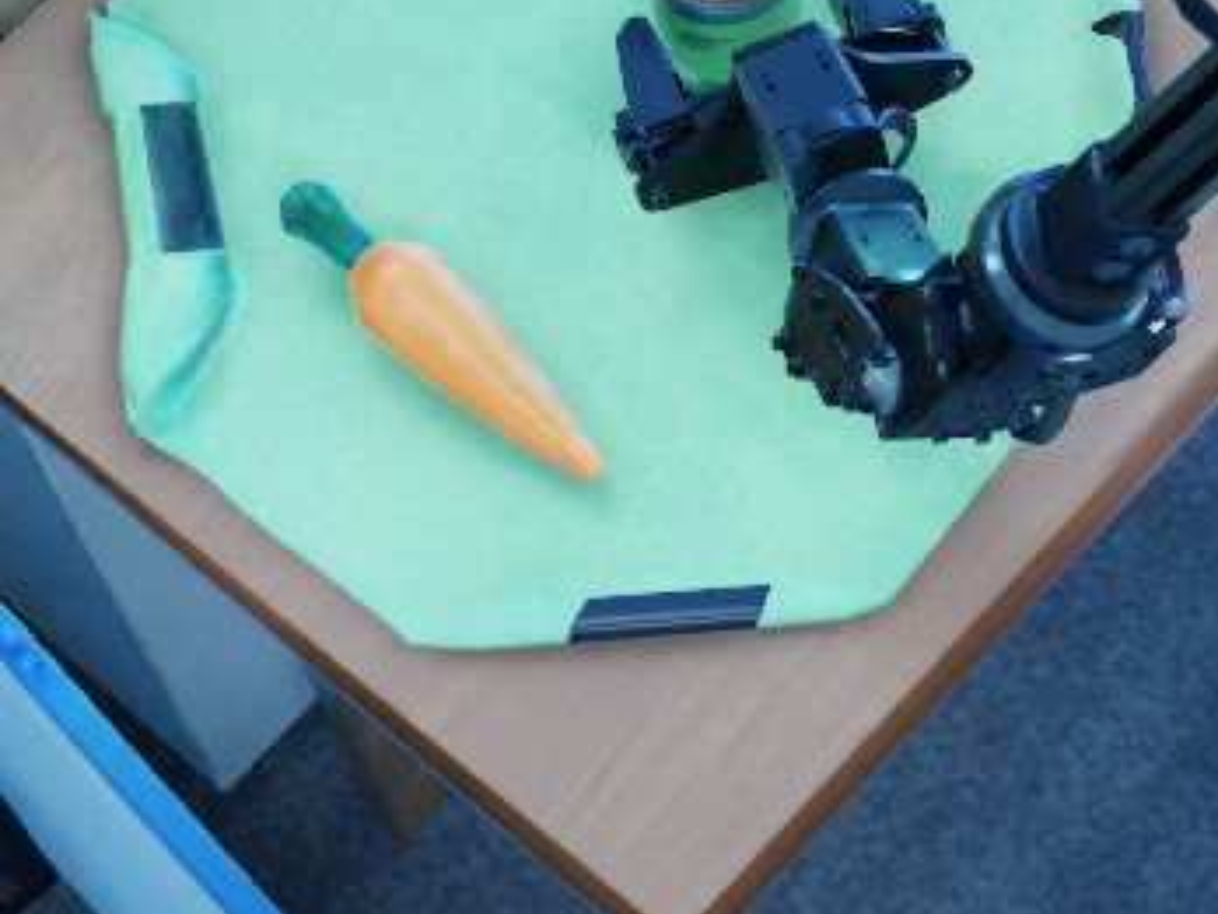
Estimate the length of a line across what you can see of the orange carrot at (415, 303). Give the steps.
Real span ≈ 12.1 cm
Edge pixels: (294, 182), (594, 482)
Apparent span = √((594 − 294)² + (482 − 182)²) = 424 px
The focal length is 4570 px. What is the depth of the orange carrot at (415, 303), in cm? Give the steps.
Distance = focal length × real span / apparent span = 4570 × 12.1 / 424 = 130.4 cm
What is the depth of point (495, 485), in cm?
128.6
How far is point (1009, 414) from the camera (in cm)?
117.1
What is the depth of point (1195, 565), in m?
2.015
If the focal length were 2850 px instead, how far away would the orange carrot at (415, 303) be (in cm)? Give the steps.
Distance = focal length × real span / apparent span = 2850 × 12.1 / 424 = 81.3 cm
